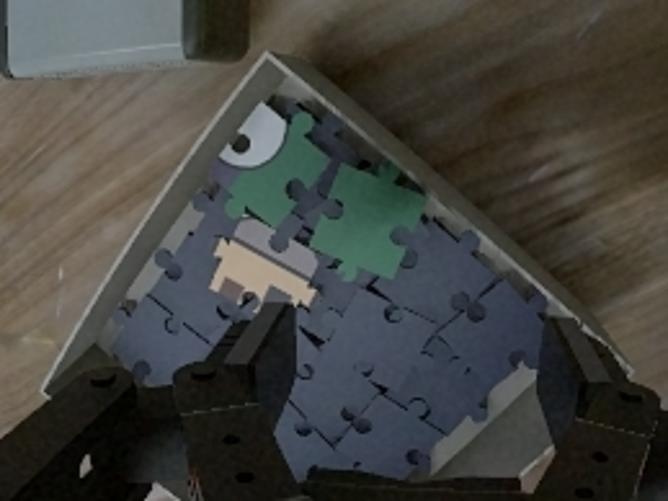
Based on this photo, what's the distance between the surface at (x=622, y=34) and the surface at (x=282, y=47)? -> It comes to 0.124 metres.
What is the distance between the camera and the surface at (x=181, y=96)? -> Maybe 0.231 metres.
Find the distance between the surface at (x=612, y=448) and the camera. -> It's about 0.079 metres away.
The surface at (x=19, y=269) and the surface at (x=181, y=96): distance? -> My estimate is 0.111 metres.
Judging from the image, how far is the surface at (x=447, y=313) from the surface at (x=612, y=448)? -> Around 0.148 metres, point to point.
